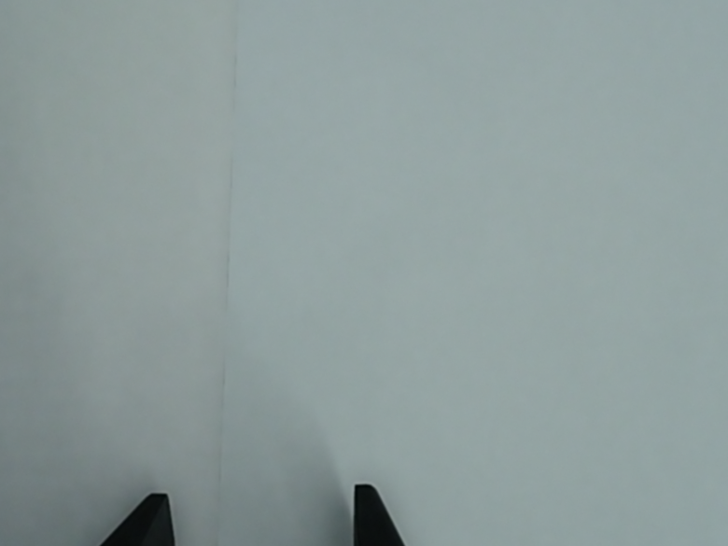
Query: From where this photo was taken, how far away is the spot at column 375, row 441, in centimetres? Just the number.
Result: 14.7
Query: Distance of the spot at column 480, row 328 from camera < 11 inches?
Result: Yes
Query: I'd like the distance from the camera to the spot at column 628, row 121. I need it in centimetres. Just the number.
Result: 16.9
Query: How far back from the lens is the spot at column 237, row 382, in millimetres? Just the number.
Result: 150
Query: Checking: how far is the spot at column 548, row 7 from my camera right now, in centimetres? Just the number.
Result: 17.6
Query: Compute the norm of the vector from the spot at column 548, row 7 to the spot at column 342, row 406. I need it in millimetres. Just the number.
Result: 99
